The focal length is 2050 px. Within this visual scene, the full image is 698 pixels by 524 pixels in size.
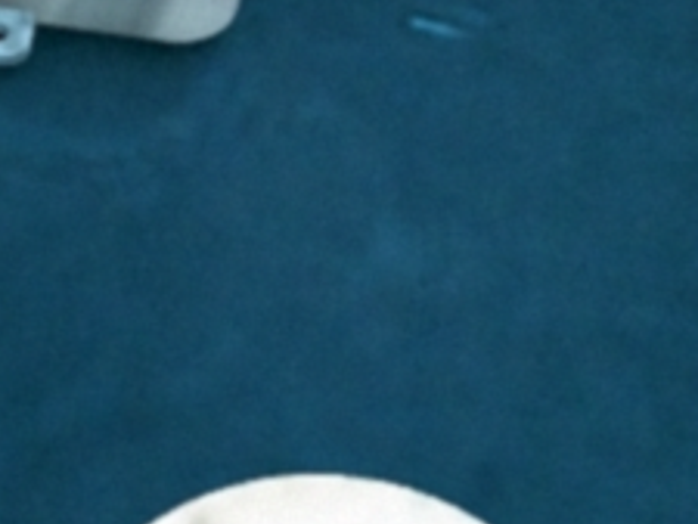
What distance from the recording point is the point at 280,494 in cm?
20.5

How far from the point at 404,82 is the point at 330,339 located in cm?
6.0

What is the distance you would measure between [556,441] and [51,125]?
0.332 feet

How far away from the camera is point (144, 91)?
35.6 cm

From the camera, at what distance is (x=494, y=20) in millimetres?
379

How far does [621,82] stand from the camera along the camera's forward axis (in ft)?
1.22

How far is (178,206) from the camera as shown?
341 millimetres

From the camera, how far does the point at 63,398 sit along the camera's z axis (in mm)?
314

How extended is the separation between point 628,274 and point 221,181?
0.07 meters

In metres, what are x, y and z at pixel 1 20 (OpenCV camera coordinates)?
(-0.059, -0.041, 0.356)

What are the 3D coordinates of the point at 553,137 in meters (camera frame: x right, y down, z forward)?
(0.036, -0.022, 0.362)

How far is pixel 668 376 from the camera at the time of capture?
0.33m

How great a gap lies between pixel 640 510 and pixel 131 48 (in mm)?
123

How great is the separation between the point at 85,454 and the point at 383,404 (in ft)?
0.15

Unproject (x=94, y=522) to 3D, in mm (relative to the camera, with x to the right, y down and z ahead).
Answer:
(-37, 38, 300)

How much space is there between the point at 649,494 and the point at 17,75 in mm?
130

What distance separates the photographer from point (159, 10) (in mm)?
356

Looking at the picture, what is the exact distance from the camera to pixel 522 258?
343 mm
